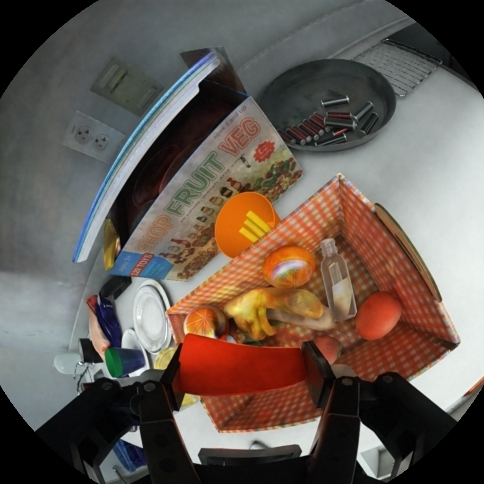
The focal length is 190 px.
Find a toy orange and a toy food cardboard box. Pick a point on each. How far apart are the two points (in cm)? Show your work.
Toy orange: pixel (280, 269), depth ≈ 17.6 cm
Toy food cardboard box: pixel (160, 177), depth ≈ 24.5 cm
Offset across the image ≈ 18.9 cm
Depth offset = 24.5 - 17.6 = 6.9 cm
Total distance = √(offset across the image² + depth offset²) = √(18.9² + 6.9²) = 20.1 cm
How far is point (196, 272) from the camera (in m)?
0.344
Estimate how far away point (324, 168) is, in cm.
25.2
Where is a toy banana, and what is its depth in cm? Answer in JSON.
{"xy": [254, 307], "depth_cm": 20.6}
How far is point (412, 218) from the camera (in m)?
0.173
